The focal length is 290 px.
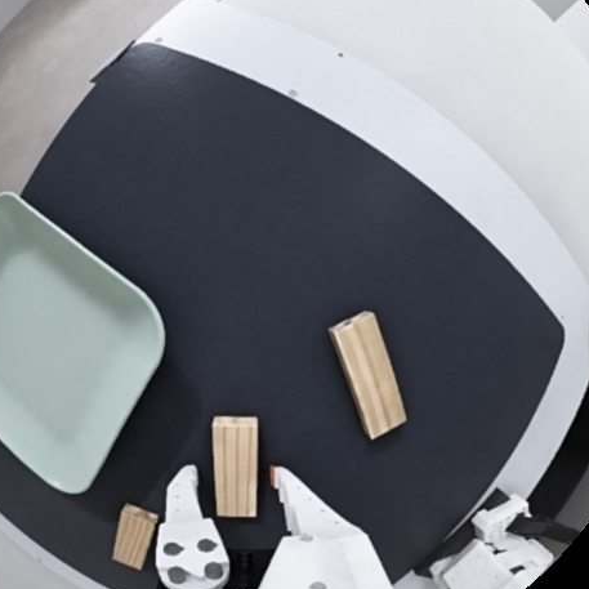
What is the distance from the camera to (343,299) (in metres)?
0.144

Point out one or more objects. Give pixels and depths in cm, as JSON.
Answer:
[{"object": "wooden block", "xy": [239, 469], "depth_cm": 12.9}, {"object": "light green plate", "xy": [86, 324], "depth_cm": 12.0}]

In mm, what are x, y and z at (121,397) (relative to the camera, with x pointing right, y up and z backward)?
(-78, -50, -114)

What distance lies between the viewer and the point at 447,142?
15.4 centimetres

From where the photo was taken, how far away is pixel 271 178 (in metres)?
0.136

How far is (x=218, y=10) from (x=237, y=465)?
11.02 inches

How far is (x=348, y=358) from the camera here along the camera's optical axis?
134mm

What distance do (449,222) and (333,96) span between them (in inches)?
3.89

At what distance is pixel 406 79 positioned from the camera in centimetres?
15.6

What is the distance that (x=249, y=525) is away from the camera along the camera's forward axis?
0.467 feet

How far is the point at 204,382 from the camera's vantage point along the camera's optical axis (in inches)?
5.31

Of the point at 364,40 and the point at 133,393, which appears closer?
the point at 133,393

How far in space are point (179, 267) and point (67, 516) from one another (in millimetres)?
206

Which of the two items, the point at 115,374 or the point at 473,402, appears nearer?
the point at 115,374

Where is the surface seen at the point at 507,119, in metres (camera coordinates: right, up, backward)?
(0.188, 0.137, -0.172)

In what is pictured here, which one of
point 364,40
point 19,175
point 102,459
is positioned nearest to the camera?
point 102,459

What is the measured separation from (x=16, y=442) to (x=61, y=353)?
0.241 ft

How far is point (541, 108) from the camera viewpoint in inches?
7.20
